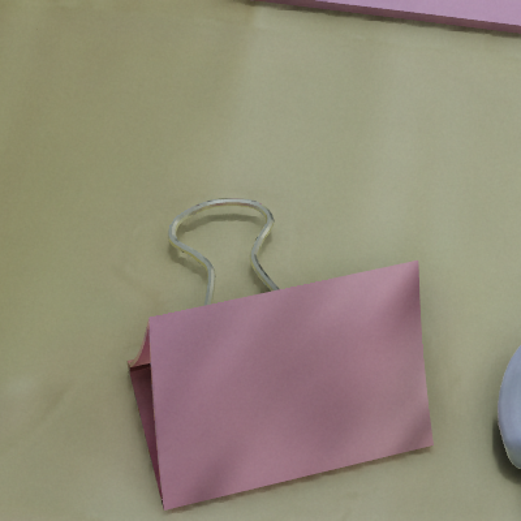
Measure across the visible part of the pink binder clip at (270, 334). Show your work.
True size ~ 5.4 cm
Edge pixels: (127, 369), (419, 299)
Size in pixels = sqrt((419 - 127)**2 + (369 - 299)**2) = 300 px
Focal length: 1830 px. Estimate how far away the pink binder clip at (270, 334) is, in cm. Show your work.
Depth = focal length * true size / size in pixels = 1830 * 5.4 / 300 = 32.9 cm
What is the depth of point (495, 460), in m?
0.33
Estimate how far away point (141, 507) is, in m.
0.31
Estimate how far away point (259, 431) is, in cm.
31.9
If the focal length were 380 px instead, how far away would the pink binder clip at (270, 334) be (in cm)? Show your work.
Depth = focal length * true size / size in pixels = 380 * 5.4 / 300 = 6.8 cm
